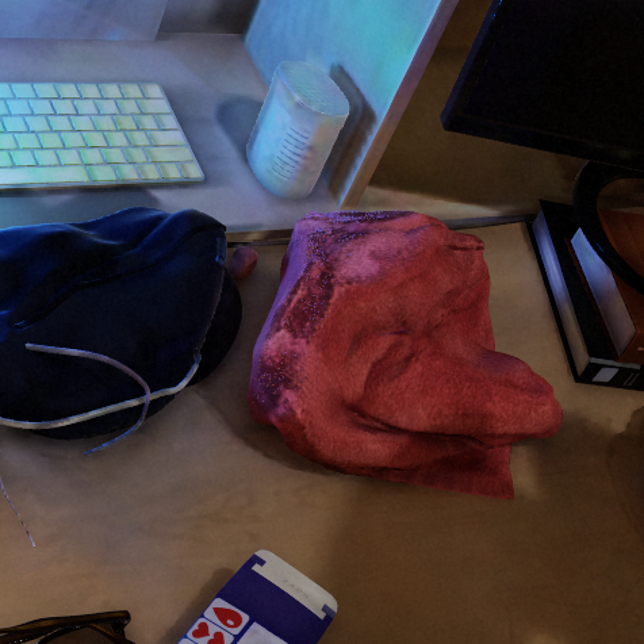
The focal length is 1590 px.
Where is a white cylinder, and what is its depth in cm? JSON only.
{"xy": [282, 165], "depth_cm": 134.8}
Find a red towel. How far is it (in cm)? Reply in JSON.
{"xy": [414, 363], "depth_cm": 120.3}
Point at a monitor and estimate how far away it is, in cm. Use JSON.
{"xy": [620, 14], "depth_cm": 125.8}
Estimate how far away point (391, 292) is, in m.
1.182
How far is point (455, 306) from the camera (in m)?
1.244
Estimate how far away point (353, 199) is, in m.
1.391
